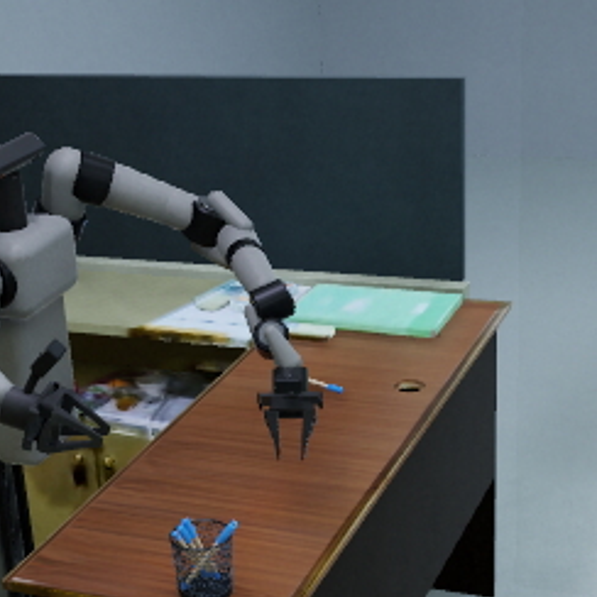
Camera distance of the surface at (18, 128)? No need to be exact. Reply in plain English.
Close to 354 cm.
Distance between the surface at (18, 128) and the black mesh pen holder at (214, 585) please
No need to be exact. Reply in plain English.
178 cm or so.
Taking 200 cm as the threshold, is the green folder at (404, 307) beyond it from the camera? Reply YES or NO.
YES
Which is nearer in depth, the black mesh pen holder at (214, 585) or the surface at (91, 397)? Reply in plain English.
The black mesh pen holder at (214, 585).
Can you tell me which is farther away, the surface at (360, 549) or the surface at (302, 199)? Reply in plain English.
the surface at (302, 199)
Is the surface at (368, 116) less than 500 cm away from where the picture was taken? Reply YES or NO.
YES
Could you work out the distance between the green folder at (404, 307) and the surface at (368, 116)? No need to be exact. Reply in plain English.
It comes to 44 cm.
